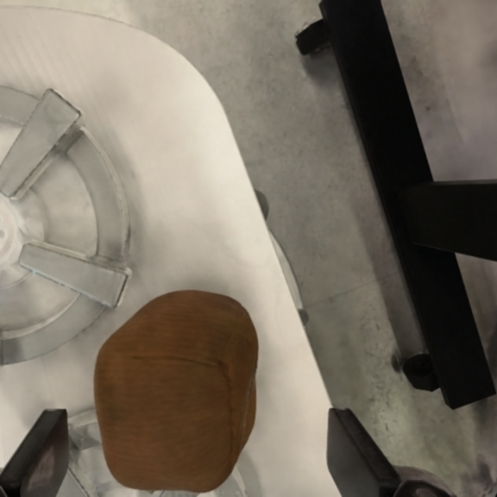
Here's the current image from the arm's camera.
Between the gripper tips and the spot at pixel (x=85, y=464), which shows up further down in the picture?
the spot at pixel (x=85, y=464)
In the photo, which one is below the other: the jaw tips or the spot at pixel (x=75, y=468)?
the spot at pixel (x=75, y=468)
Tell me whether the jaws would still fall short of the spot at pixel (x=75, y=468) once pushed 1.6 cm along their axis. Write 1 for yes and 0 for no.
1
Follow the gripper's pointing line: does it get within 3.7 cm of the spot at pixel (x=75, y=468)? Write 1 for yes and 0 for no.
0
